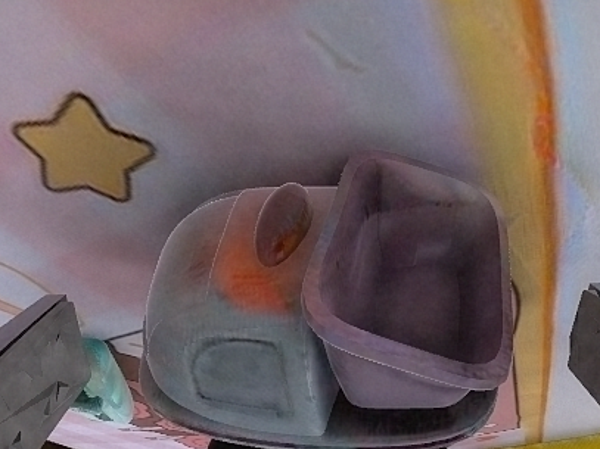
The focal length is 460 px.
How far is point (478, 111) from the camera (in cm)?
6.3
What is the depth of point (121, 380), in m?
0.156
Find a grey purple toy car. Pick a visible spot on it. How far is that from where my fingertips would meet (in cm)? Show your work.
Where the fingertips would meet: at (330, 337), depth ~ 7.2 cm
Grey purple toy car: at (385, 270), depth ~ 8.1 cm
Forward = object depth - fingertip depth = 8.1 - 7.2 = 0.9 cm
Right of the fingertips ~ 1.0 cm
Down from the fingertips ~ -1.1 cm
Distance = sqrt(forward**2 + right**2 + down**2) = sqrt(0.9**2 + 1.0**2 + (-1.1)**2) = 1.7 cm
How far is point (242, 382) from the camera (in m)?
0.063
